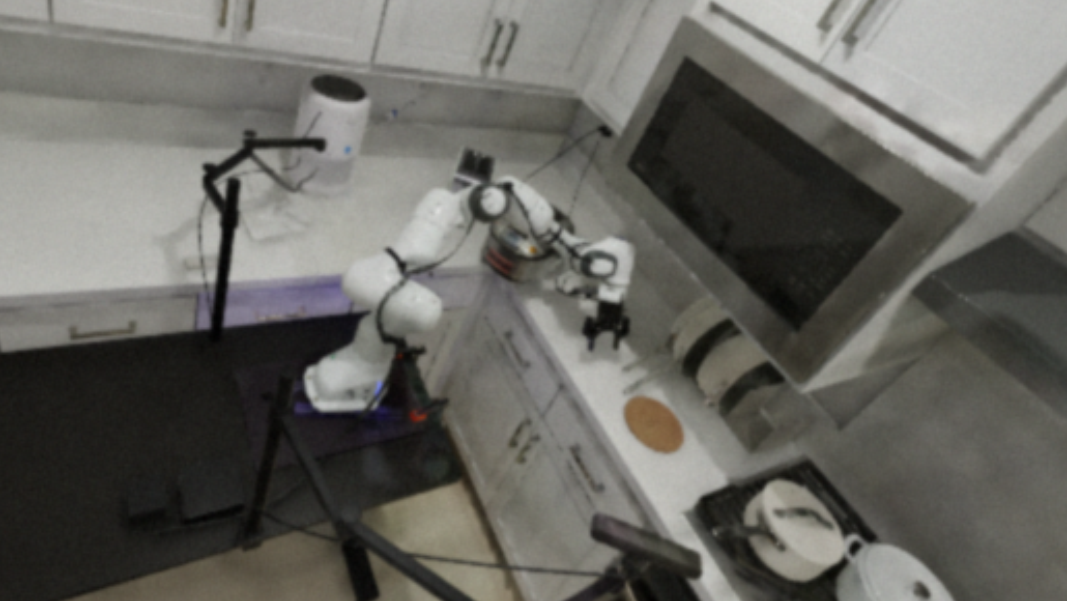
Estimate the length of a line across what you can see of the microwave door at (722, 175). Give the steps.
Actual size ≈ 31.5 cm
Endpoints: (686, 221), (770, 116)
Size in the image = √((770 − 686)² + (221 − 116)²) = 134 px
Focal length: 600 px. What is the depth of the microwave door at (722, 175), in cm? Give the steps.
Distance from the camera = focal length × actual size ÷ size in the image = 600 × 31.5 ÷ 134 = 141.0 cm
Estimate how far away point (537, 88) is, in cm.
213.5
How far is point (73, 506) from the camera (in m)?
1.230
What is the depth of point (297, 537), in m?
2.073
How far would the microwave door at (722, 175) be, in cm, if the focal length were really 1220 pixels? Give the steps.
Distance from the camera = focal length × actual size ÷ size in the image = 1220 × 31.5 ÷ 134 = 286.8 cm
